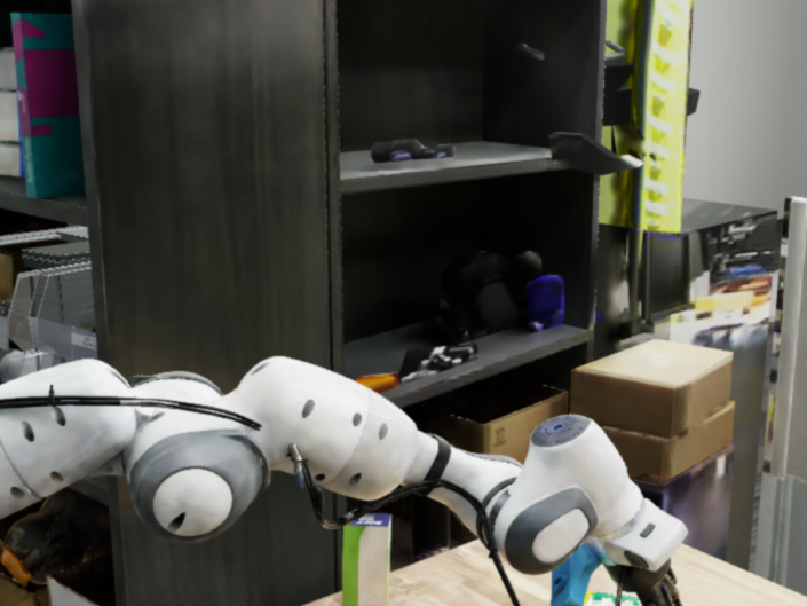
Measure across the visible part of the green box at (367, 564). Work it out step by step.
True size ~ 6.1 cm
Edges: (342, 563), (390, 565)
Size in pixels = sqrt((390 - 342)**2 + (565 - 563)**2) = 48 px
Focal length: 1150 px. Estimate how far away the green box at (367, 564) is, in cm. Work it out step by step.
Depth = focal length * true size / size in pixels = 1150 * 6.1 / 48 = 146.1 cm
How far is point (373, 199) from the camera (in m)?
2.209
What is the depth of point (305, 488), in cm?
180.0
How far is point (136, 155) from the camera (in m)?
1.459
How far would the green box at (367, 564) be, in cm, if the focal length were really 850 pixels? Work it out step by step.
Depth = focal length * true size / size in pixels = 850 * 6.1 / 48 = 108.0 cm
